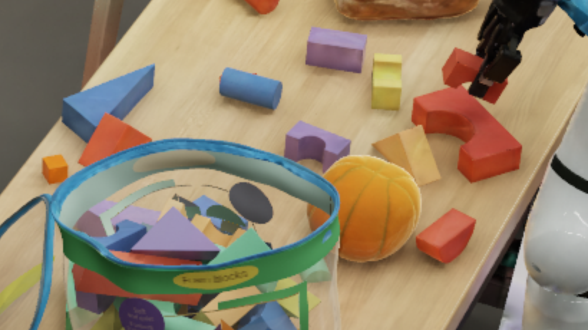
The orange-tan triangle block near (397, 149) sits 4.84 m from the camera.
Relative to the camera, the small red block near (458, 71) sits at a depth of 4.85 m.
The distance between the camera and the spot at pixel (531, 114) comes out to 4.98 m.
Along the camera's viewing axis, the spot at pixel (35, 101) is 6.62 m out.
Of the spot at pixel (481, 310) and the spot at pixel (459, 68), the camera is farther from the spot at pixel (481, 310).
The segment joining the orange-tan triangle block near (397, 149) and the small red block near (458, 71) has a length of 0.13 m.
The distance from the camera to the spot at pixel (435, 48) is 5.08 m.
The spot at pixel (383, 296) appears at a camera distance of 4.64 m.
